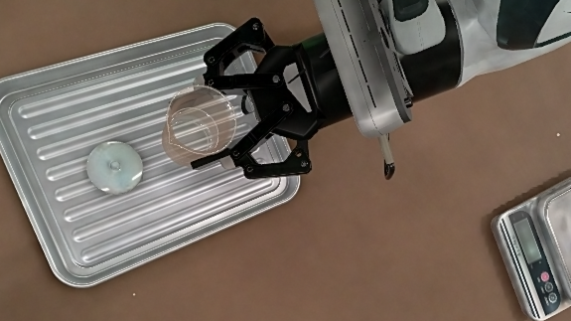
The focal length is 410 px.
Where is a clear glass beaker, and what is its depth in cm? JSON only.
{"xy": [203, 112], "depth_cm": 38.6}
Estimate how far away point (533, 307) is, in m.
0.519
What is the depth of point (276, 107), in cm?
34.8
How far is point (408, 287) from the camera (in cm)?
48.9
